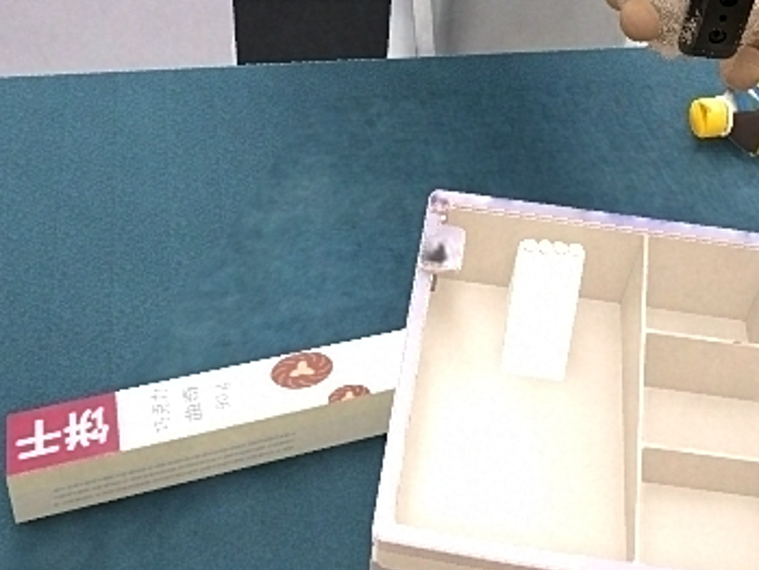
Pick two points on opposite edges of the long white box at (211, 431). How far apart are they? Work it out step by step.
True size ≈ 5.8 cm
Opposite edges: (199, 374), (221, 474)
Size in pixels = √((221 − 199)² + (474 − 374)²) = 102 px
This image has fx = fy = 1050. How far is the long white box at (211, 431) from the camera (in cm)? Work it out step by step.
Depth = focal length × true size ÷ size in pixels = 1050 × 5.8 ÷ 102 = 59.7 cm
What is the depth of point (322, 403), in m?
0.584
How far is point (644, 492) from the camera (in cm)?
39.6
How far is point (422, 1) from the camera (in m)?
1.100
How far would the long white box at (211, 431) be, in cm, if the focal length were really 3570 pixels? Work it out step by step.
Depth = focal length × true size ÷ size in pixels = 3570 × 5.8 ÷ 102 = 203.0 cm
